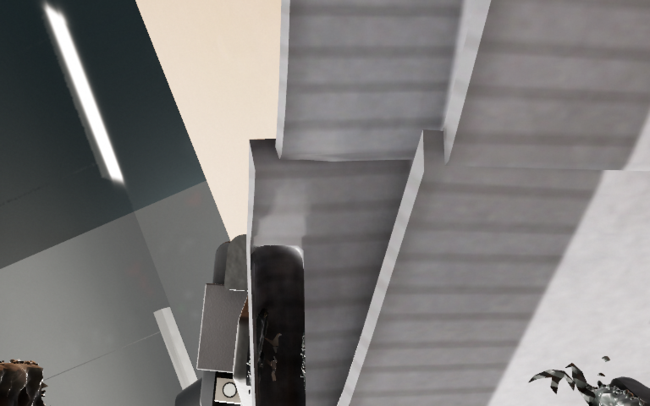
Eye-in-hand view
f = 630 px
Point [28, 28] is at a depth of one hundred ten centimetres.
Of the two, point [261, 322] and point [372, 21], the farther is point [261, 322].
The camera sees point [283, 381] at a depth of fifteen centimetres.
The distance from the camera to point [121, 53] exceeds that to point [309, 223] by one hundred twenty centimetres.
